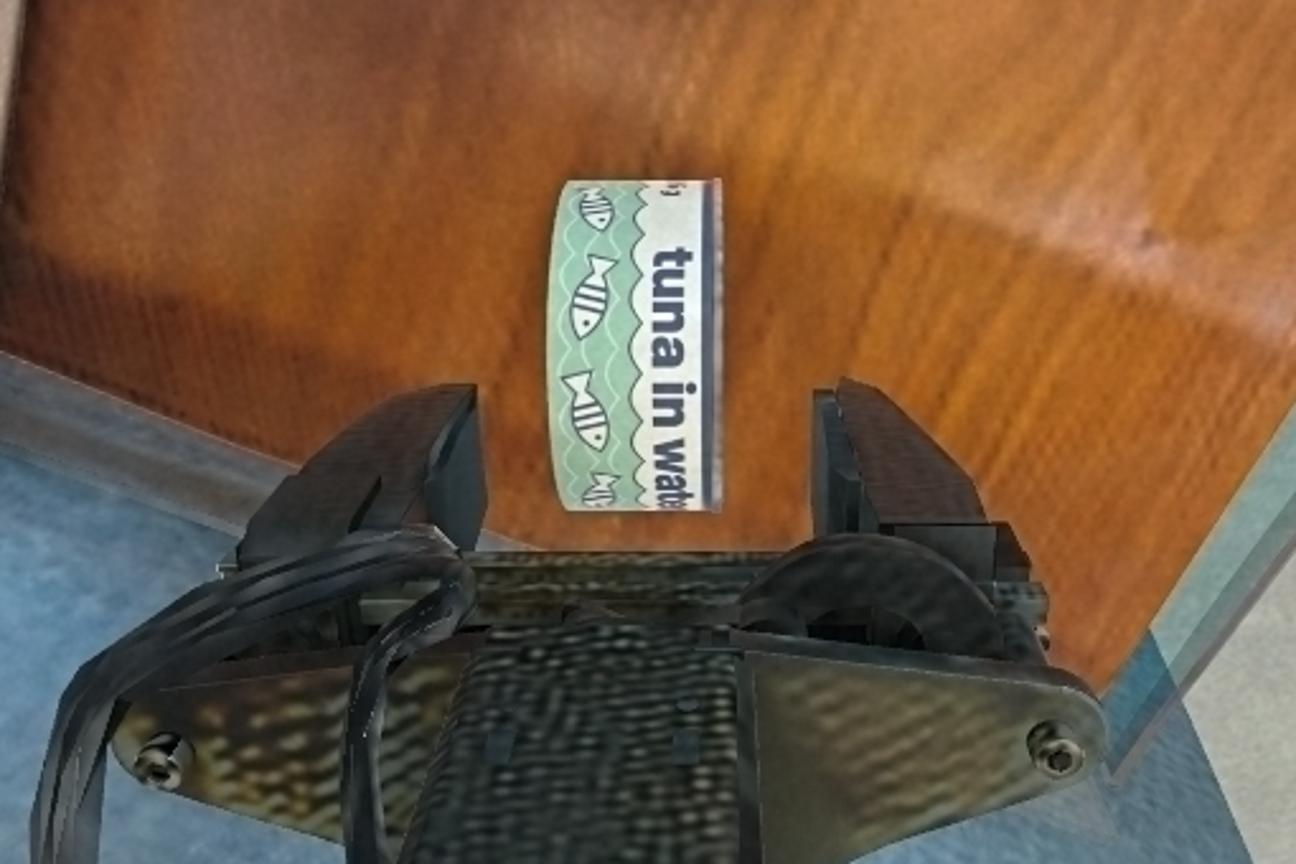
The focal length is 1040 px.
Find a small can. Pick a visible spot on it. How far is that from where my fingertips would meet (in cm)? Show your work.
Where the fingertips would meet: at (650, 441), depth ≈ 16.8 cm
Small can: at (654, 395), depth ≈ 17.4 cm
Ahead = object depth - fingertip depth = 17.4 - 16.8 = 0.6 cm
Right of the fingertips ≈ 0.0 cm
Down from the fingertips ≈ -0.7 cm
Distance = √(ahead² + right² + down²) = √(0.6² + 0.0² + (-0.7)²) = 0.9 cm
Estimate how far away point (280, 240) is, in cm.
23.2
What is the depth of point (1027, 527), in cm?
25.9
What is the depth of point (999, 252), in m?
0.234
